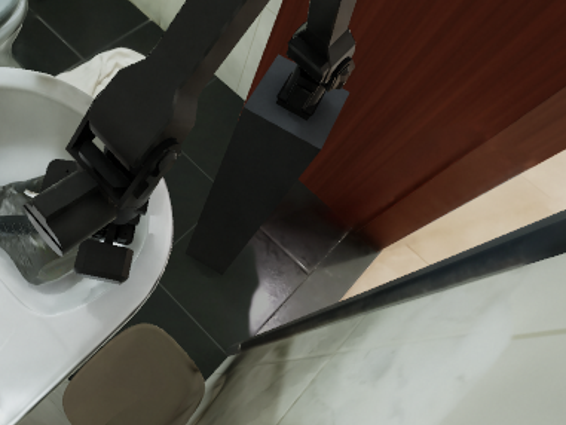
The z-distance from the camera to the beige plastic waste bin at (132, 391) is 38.6 inches.
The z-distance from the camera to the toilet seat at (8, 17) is 39.3 inches.
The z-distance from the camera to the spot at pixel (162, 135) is 11.8 inches.
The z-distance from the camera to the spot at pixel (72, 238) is 12.5 inches.
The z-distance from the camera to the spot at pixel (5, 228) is 20.4 inches.
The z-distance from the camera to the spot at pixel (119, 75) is 11.6 inches.
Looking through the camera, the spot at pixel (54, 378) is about 15.9 inches away.
